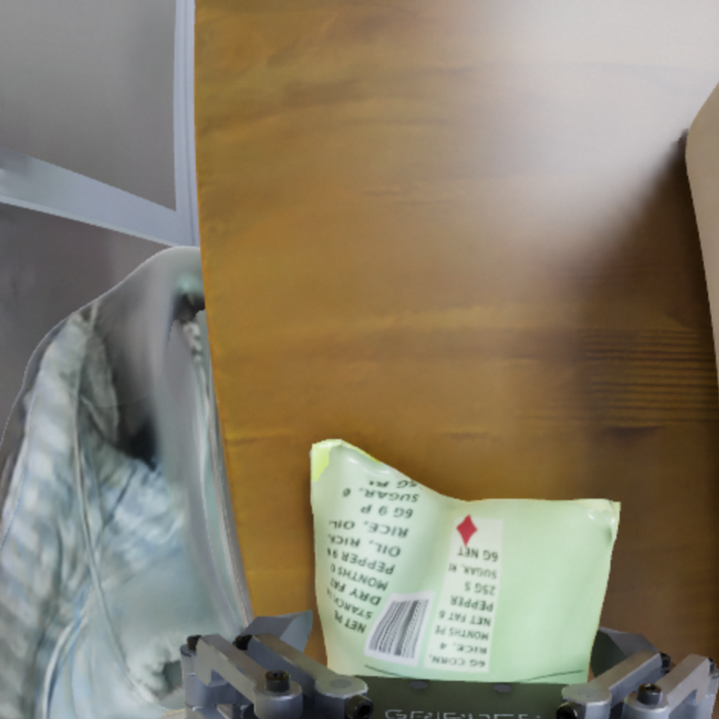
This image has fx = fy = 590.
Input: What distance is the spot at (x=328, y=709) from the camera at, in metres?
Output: ~0.103 metres
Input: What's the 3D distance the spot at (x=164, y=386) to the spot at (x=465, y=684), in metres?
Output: ~0.261 metres
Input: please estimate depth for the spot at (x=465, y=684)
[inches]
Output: ~4.8 inches
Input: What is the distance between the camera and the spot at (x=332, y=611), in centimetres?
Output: ~18.1 centimetres
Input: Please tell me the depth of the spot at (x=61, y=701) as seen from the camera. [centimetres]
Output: ~31.9 centimetres
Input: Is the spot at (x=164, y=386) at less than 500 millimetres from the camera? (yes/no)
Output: yes
